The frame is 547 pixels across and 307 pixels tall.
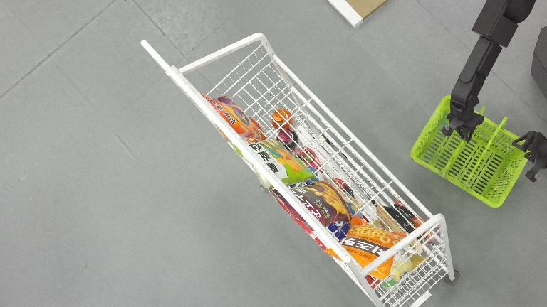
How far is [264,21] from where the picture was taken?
12.448 ft

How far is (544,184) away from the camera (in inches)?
134.26

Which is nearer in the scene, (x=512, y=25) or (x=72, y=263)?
(x=512, y=25)

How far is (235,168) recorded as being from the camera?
3.649 m

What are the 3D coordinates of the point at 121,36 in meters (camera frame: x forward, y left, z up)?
(3.898, 0.607, 0.468)

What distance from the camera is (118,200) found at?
3.704 metres

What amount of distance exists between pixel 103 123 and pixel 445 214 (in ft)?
4.463

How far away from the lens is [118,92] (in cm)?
383.2

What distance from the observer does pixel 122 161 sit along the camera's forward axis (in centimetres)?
374.6

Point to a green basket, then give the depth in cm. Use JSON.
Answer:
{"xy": [433, 131], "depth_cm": 347.2}

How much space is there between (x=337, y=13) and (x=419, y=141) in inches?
28.32

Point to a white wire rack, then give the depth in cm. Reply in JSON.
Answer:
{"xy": [343, 254], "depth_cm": 201.0}

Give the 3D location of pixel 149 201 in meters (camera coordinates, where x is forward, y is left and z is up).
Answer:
(3.679, 0.465, -0.181)

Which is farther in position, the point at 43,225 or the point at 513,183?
the point at 43,225

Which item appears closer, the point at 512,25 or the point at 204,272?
the point at 512,25

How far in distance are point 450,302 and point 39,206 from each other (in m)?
1.592

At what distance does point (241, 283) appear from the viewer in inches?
138.65

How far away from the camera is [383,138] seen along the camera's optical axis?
3570mm

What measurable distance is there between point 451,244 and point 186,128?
42.78 inches
